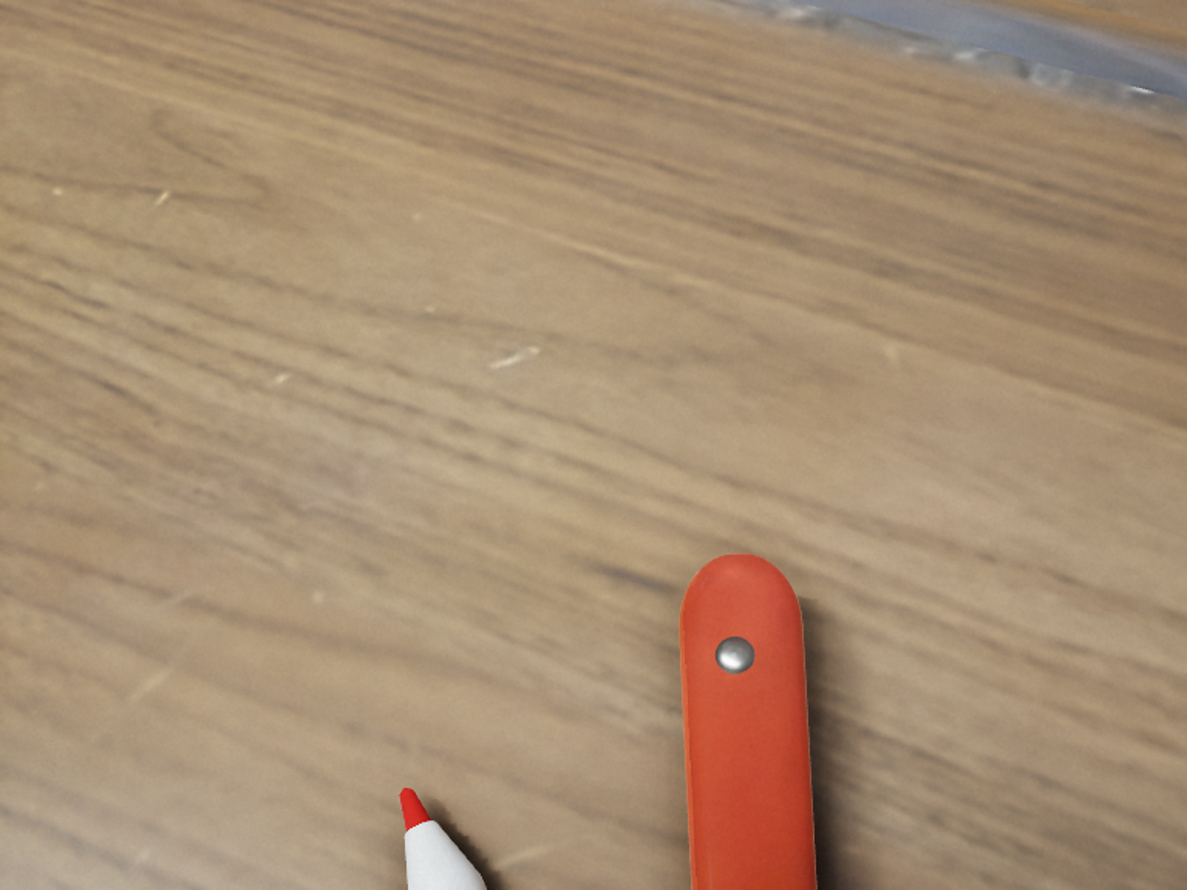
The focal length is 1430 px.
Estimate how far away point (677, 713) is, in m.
0.221
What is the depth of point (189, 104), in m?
0.296
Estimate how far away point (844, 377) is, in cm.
24.9
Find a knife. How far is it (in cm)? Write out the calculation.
Position in the image: (745, 600)
Edges: (683, 726), (808, 719)
Size in the image = sqrt((808 - 683)**2 + (726 - 719)**2) = 125 px
Actual size ~ 1.7 cm
Distance = focal length * actual size / size in the image = 1430 * 1.7 / 125 = 19.4 cm
